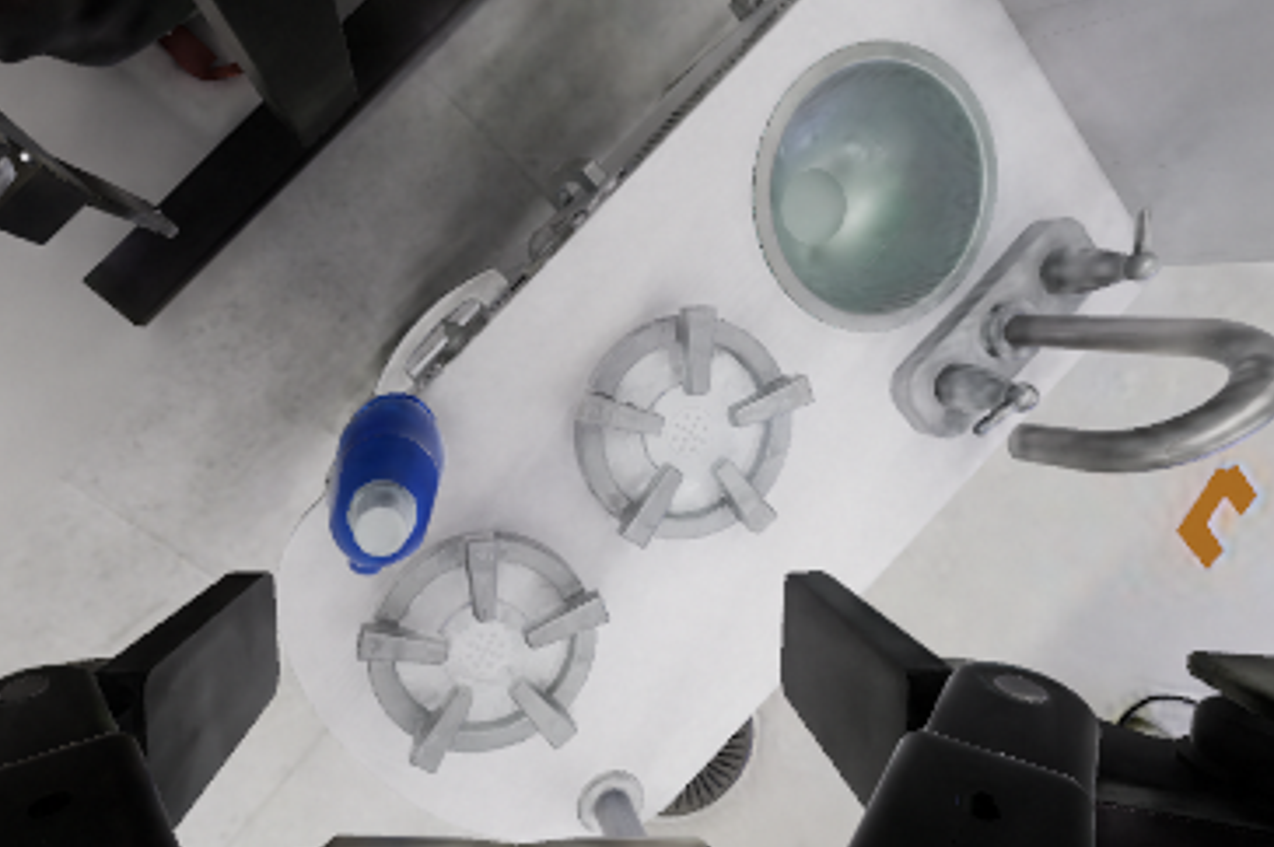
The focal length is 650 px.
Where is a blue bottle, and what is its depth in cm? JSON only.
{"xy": [383, 446], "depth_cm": 26.2}
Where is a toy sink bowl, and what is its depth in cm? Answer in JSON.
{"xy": [866, 208], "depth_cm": 45.0}
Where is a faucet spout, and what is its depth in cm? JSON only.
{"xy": [1261, 376], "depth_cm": 26.2}
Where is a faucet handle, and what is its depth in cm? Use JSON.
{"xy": [967, 397], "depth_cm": 38.1}
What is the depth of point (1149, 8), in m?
0.333
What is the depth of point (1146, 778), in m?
0.060
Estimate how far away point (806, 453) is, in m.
0.407
